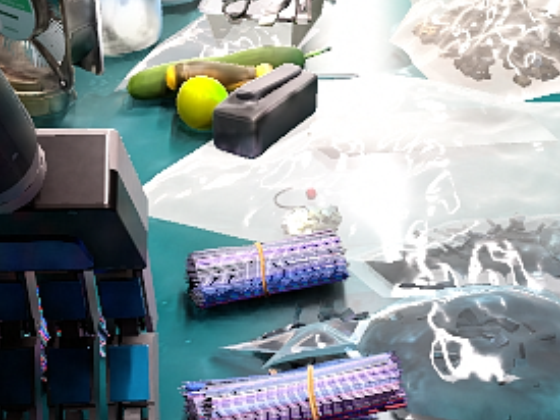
Q: What depth would a depth sensor at the camera report for the translucent plastic bag at (428, 158) (mm)?
A: 948
Q: Please verify whether the lens is less than 800 millimeters from pixel (9, 255). Write 1 for yes and 0 for no.
A: 1
Q: Check whether the distance from the camera to pixel (53, 196) is below 400 millimeters. Write 1 for yes and 0 for no.
A: 0
